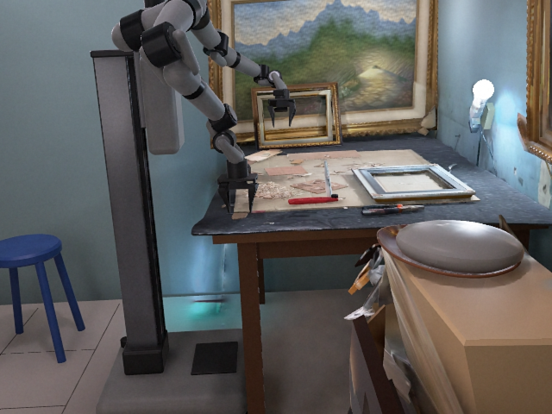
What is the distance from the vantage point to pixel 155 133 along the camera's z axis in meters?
1.738

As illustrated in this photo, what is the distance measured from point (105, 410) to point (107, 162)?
29.63 inches

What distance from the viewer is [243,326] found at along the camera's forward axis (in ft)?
5.419

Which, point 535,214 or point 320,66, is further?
point 320,66

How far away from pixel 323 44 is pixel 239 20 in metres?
0.377

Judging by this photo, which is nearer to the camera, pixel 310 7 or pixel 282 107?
pixel 282 107

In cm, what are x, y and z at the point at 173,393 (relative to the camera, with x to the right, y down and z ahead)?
(-31.6, 57.7, 185.0)

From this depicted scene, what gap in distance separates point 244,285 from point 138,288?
459 millimetres

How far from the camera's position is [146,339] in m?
1.957

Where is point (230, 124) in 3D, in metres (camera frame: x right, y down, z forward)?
(-0.118, -0.214, 1.558)

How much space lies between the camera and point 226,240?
1.538 metres

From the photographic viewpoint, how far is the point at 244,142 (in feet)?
8.615

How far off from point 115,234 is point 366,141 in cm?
126.7

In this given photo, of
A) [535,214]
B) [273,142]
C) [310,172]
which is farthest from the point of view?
[273,142]

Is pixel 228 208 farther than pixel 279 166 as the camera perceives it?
No

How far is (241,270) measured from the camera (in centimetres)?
160.5

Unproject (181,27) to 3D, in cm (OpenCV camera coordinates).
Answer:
(-22.2, -42.2, 140.5)

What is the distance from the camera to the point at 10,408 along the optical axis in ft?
7.055

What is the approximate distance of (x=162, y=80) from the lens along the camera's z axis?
4.578 feet

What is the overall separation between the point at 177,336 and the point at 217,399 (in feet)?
1.407

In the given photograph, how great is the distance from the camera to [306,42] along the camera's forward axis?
2.607 m

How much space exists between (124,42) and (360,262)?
84.1cm

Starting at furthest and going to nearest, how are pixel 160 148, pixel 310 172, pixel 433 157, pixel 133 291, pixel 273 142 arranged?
pixel 273 142
pixel 433 157
pixel 310 172
pixel 133 291
pixel 160 148
